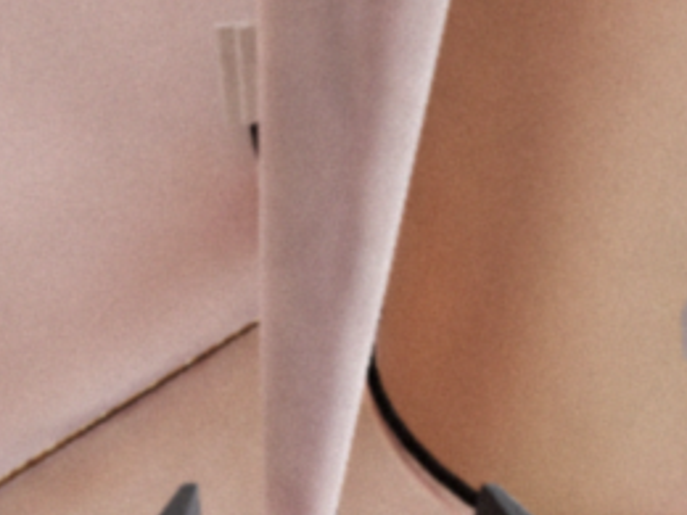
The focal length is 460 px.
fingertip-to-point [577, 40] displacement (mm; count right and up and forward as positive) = [128, 91, 174]
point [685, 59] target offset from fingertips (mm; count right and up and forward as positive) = [160, 83, 145]
